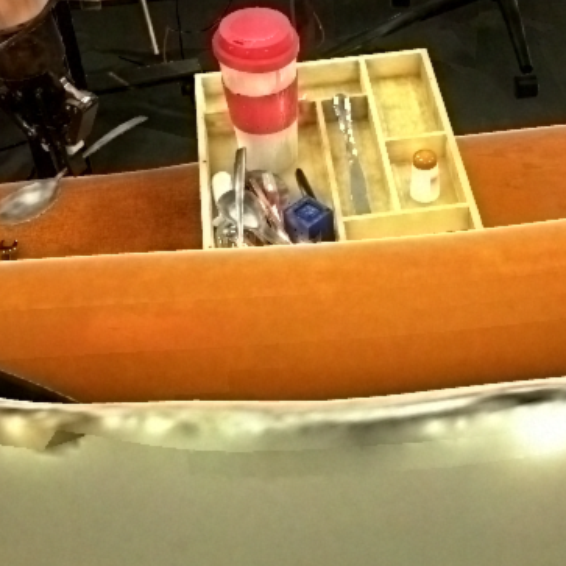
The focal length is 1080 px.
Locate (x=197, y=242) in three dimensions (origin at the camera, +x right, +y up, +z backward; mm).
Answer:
(-110, 52, -1414)

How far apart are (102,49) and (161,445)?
236.1 centimetres

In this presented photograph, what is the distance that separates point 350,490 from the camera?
50.2 cm

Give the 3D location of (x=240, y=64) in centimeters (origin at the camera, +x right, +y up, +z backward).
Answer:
(-4.5, 23.5, -119.1)

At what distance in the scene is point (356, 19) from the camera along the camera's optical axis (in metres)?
2.79

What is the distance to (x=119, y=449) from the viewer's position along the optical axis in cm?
53.2

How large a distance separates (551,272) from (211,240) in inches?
21.13

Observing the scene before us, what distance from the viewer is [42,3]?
1.06 metres

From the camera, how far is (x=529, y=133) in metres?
1.57

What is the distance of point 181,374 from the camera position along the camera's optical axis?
705 mm

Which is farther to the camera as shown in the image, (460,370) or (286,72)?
(286,72)

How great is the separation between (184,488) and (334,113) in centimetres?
90.1

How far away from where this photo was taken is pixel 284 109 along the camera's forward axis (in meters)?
1.25

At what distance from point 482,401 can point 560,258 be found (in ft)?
0.87

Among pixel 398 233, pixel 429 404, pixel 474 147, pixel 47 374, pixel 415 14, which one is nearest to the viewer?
pixel 429 404

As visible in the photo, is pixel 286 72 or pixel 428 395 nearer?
pixel 428 395

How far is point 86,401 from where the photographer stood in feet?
2.33
